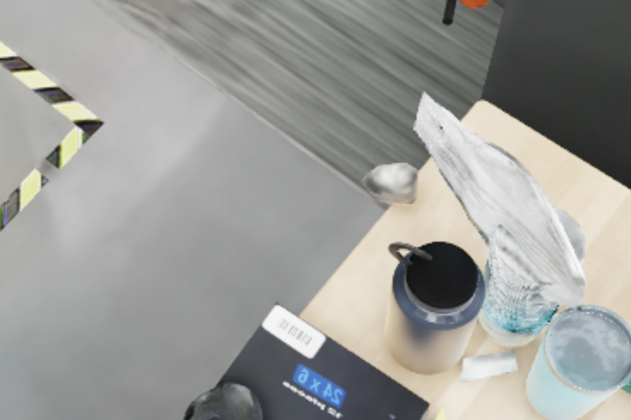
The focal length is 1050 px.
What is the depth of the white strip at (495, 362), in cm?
112.6
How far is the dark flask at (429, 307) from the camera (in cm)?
103.9
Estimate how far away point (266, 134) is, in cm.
243.4
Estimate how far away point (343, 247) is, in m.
2.29
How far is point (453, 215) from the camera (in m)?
1.20
